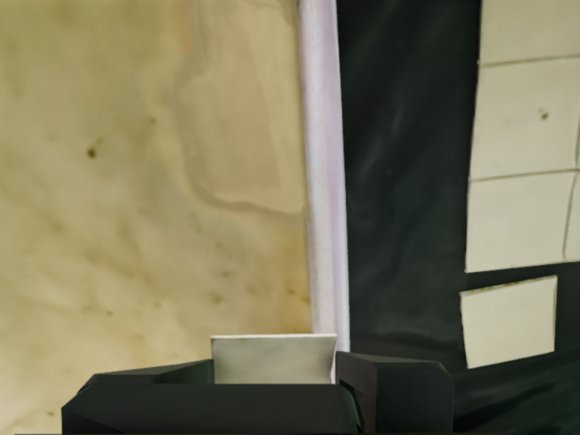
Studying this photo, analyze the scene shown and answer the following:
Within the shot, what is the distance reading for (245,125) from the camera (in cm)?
20.7

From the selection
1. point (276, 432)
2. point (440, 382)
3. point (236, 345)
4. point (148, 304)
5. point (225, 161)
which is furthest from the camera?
point (148, 304)

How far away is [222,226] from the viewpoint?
8.99 inches

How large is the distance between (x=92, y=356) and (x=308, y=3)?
8.35 inches

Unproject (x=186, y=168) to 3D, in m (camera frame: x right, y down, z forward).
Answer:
(-0.049, -0.023, 0.218)

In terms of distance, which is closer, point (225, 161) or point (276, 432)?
point (276, 432)

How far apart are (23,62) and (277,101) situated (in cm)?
11.2

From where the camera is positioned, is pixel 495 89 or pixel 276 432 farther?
pixel 495 89

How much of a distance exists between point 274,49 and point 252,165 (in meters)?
0.05

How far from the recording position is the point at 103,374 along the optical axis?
0.12 meters

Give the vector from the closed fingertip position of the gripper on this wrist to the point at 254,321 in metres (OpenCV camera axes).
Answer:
(-0.013, -0.010, 0.050)

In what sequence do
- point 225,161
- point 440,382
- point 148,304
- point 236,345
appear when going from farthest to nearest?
point 148,304
point 225,161
point 236,345
point 440,382

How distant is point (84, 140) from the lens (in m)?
0.21

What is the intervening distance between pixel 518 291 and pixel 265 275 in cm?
14.2

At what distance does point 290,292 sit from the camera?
0.23 meters

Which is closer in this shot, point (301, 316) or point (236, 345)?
point (236, 345)

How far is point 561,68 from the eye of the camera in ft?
0.71

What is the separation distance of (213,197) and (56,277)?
93 mm

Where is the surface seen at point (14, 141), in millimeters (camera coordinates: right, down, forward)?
(-127, -35, 214)

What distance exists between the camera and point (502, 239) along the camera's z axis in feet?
0.81

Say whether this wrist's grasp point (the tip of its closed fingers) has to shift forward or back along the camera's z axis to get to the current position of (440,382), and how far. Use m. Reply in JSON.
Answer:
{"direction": "back", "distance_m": 0.076}

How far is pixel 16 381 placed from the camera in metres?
0.25

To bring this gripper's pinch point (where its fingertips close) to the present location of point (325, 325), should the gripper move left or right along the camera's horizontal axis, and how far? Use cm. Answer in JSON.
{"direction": "right", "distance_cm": 2.4}

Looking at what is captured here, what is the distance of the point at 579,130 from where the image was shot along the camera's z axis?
225 millimetres

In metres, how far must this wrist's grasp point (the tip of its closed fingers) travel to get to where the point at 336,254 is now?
0.06

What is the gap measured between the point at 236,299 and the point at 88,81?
0.411 ft

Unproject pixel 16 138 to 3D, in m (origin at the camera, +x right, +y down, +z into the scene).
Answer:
(-0.126, -0.036, 0.213)
